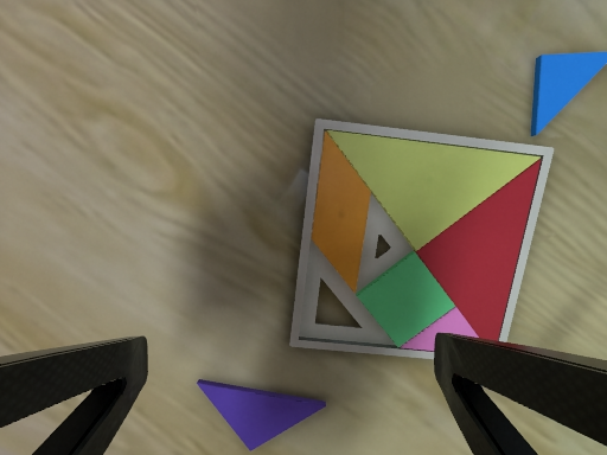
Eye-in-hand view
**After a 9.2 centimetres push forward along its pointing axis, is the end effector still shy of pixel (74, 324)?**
No.

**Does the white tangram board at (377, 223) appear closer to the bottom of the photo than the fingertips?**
No.

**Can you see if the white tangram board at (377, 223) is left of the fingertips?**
No.

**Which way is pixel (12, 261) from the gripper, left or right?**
left

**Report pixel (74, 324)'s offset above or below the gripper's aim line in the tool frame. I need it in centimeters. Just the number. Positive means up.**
-2.0

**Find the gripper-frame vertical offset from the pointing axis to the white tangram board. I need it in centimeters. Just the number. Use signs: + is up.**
+4.1

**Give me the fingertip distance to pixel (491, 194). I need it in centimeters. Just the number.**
13.2

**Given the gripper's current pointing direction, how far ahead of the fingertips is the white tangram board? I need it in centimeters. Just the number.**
5.9

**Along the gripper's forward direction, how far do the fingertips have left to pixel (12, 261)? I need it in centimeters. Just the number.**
6.1

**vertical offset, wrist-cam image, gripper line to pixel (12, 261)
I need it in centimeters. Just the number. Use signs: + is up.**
+1.9

